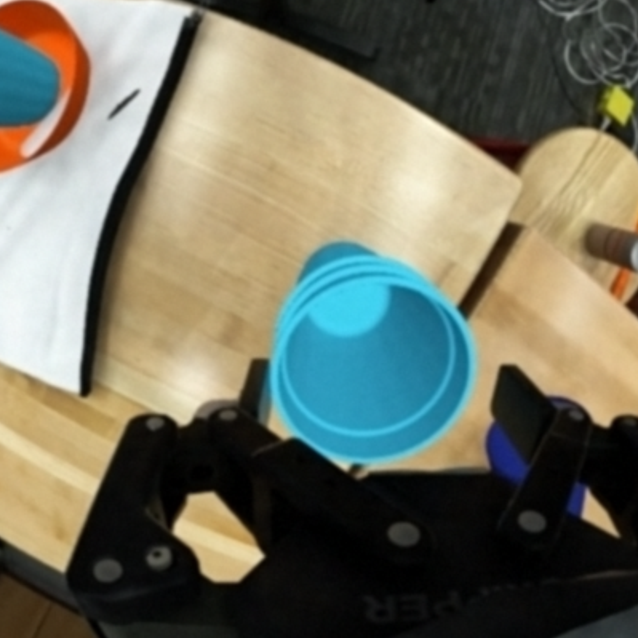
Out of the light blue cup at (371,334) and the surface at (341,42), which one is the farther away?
Probably the surface at (341,42).
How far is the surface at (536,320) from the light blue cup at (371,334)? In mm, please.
Around 147 millimeters, point to point.
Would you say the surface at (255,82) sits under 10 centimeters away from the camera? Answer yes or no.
No
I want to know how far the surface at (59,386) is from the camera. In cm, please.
29.8 centimeters.
